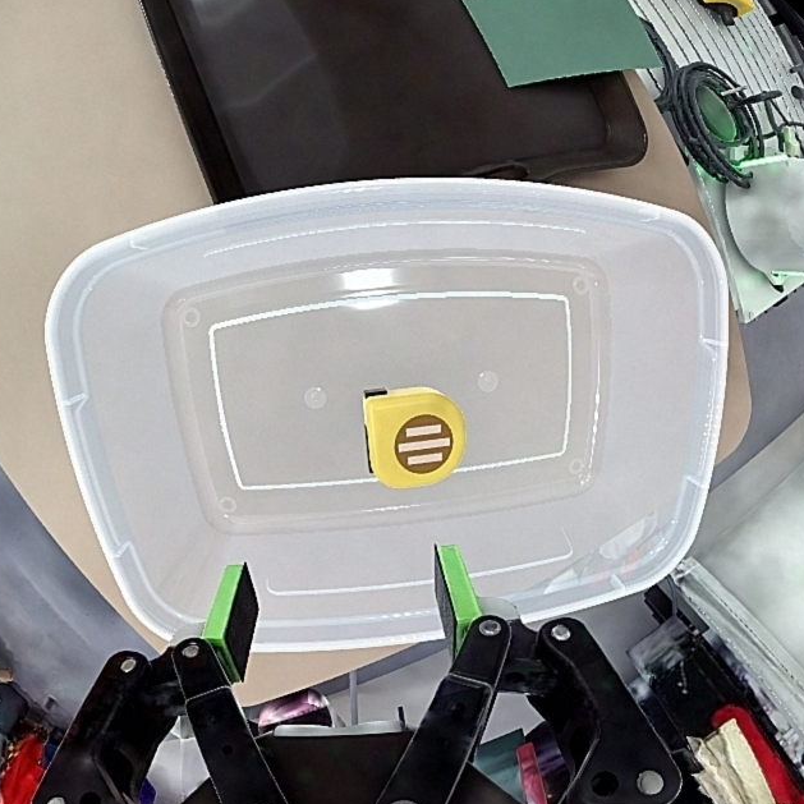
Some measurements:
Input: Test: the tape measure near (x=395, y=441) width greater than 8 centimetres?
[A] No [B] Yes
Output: [A]
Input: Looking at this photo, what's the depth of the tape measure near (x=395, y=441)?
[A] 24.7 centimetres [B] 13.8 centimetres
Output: [A]
